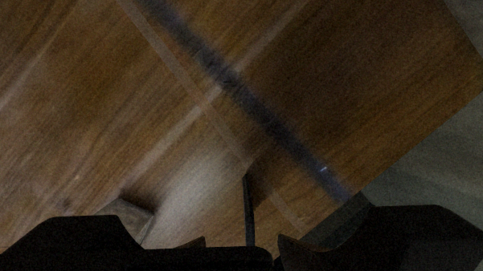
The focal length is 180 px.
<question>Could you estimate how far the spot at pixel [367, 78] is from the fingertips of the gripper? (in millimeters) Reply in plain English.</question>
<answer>The spot at pixel [367, 78] sits 222 millimeters from the gripper's fingertips.</answer>
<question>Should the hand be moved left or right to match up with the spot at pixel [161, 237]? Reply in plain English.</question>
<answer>Measured against the claw, the spot at pixel [161, 237] lies left.</answer>
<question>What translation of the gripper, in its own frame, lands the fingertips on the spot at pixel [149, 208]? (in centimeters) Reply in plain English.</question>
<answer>The fingertips will meet the spot at pixel [149, 208] after a gripper-frame move of 12.0 centimeters to the left, 4.4 centimeters down and 8.4 centimeters forward.</answer>
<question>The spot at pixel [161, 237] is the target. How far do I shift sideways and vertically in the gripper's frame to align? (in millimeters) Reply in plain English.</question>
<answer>Aligning the claw with the spot at pixel [161, 237] in the gripper frame takes 106 millimeters to the left and 87 millimeters down.</answer>
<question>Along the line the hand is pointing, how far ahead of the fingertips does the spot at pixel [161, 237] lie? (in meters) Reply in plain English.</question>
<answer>Along the gripper's pointing direction, the spot at pixel [161, 237] lies ahead of the fingertips by 0.075 meters.</answer>
